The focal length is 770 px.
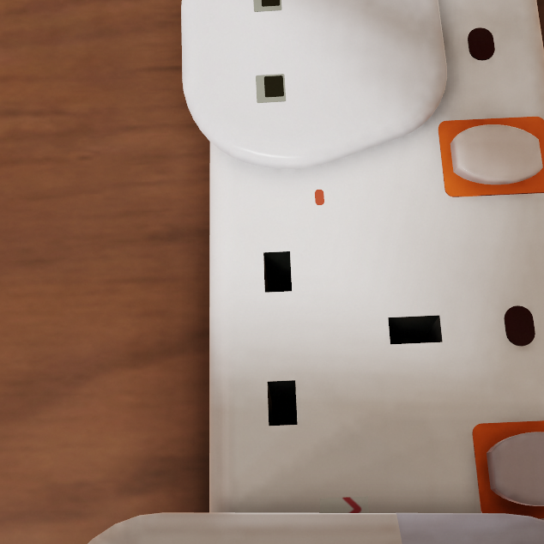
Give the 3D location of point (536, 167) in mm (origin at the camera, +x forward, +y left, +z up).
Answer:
(135, -46, 18)

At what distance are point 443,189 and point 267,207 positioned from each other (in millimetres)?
31

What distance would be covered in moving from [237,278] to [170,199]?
0.039 meters

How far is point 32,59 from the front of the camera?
0.175 m

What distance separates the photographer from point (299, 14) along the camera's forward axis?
0.144 meters

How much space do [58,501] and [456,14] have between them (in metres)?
0.118

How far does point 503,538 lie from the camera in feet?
0.273

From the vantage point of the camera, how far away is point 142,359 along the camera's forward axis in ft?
0.501

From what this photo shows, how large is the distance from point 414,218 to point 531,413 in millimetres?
38

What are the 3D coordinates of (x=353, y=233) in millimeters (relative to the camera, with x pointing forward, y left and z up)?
(134, -14, 7)

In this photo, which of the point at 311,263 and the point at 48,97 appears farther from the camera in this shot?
the point at 48,97

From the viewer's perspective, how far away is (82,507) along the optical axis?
14.4cm

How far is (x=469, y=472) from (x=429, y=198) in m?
0.047

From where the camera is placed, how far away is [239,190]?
0.450 ft

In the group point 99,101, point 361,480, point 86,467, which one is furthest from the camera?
point 99,101

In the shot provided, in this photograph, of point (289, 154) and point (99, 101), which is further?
point (99, 101)

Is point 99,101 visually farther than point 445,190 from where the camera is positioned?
Yes

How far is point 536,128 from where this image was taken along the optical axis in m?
0.138

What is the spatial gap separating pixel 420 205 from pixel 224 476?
57 millimetres

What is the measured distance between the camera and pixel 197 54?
142mm

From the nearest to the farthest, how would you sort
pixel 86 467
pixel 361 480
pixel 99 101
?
pixel 361 480, pixel 86 467, pixel 99 101

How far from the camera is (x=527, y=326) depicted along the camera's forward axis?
0.127 metres

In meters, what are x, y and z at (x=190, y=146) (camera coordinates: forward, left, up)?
(0.167, 0.017, 0.027)
